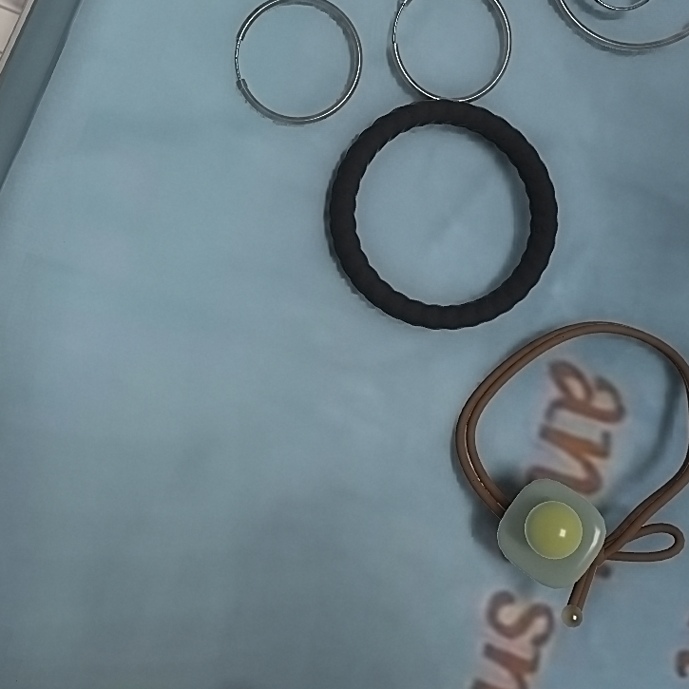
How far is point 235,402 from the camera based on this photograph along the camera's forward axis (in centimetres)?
21.6

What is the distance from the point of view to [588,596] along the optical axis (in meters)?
0.219

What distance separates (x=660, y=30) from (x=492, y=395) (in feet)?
0.333

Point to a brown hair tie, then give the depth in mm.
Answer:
[547,534], 190 mm

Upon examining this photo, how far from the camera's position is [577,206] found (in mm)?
237

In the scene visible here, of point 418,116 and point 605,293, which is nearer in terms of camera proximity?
point 418,116

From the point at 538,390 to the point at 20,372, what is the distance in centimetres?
12.5

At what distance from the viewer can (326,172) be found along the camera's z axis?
0.218 meters

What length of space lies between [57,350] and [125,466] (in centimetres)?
3.2

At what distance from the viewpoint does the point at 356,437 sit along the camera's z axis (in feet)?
0.712

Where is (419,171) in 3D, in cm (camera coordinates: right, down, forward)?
(1.8, -4.3, 22.4)

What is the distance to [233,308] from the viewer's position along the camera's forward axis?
216mm

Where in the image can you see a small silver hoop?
(482,92)

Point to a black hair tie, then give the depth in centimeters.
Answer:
(381,296), 21.2 centimeters

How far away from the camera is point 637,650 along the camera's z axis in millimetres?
216

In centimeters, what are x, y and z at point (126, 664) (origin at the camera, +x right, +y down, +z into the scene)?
(-4.9, 7.2, 21.0)

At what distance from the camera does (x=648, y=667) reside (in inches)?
8.46

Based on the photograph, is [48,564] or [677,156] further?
[677,156]

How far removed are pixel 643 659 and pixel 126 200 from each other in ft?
0.530
